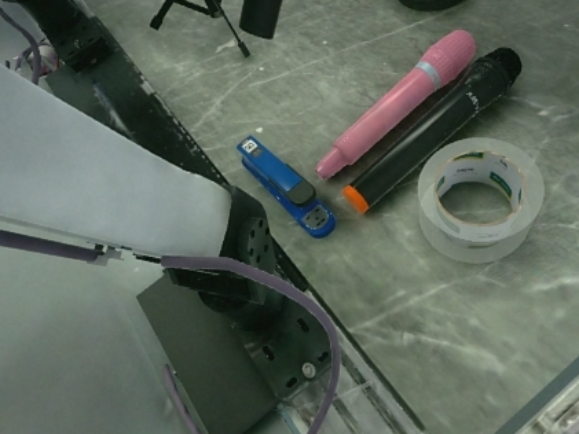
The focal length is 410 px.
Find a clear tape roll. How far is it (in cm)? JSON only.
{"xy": [508, 235], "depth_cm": 35.7}
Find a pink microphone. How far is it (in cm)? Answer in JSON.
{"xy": [417, 81], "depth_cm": 46.5}
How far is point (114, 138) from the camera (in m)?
0.192
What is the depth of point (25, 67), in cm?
69.1
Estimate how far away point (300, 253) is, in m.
0.451
